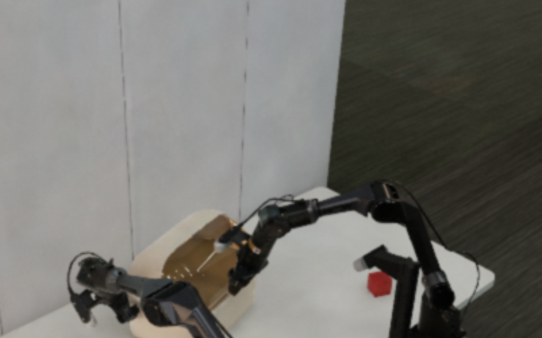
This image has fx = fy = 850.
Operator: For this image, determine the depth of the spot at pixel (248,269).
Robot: 2.00m
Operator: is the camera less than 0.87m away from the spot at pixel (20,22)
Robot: No
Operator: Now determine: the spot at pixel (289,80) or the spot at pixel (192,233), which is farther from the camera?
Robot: The spot at pixel (289,80)
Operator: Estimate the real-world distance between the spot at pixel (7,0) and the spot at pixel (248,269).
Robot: 0.79m
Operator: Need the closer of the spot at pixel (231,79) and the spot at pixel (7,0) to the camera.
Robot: The spot at pixel (7,0)
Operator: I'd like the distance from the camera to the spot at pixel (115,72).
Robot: 2.07m
